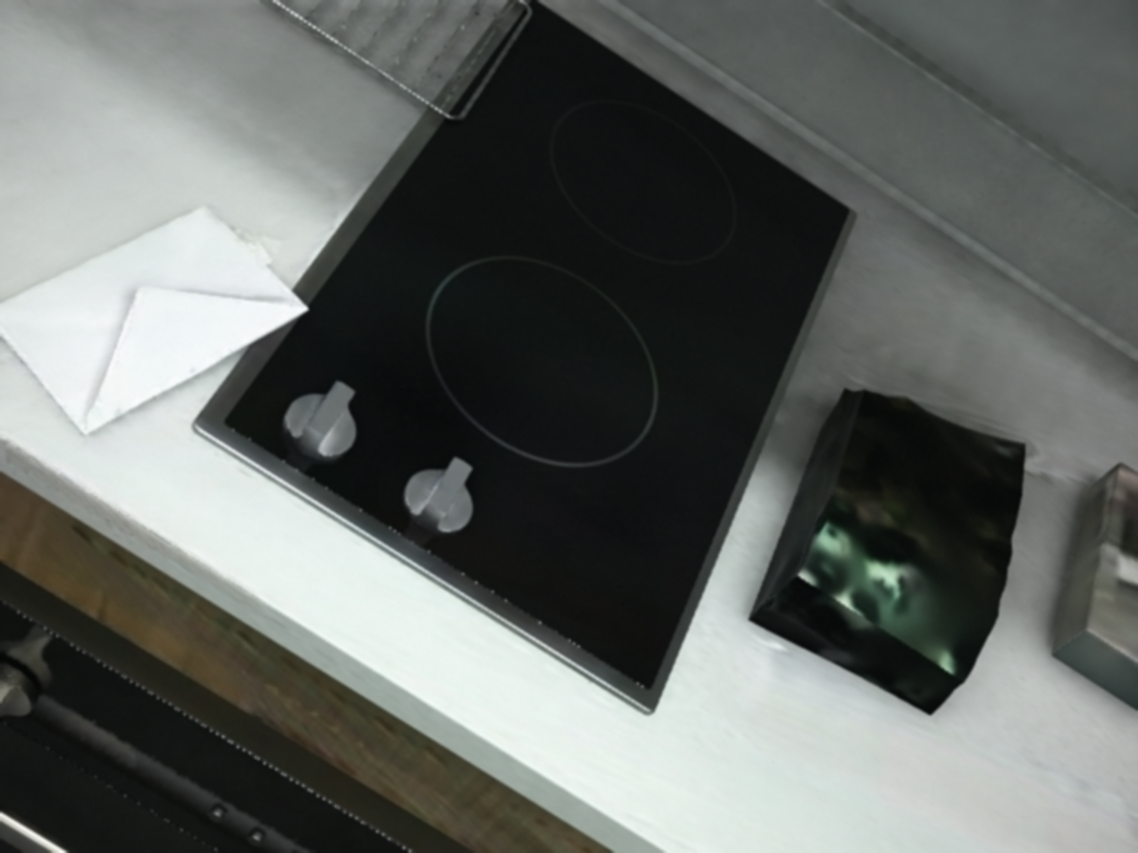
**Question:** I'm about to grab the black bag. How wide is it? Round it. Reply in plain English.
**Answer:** I'd put it at 14 cm.

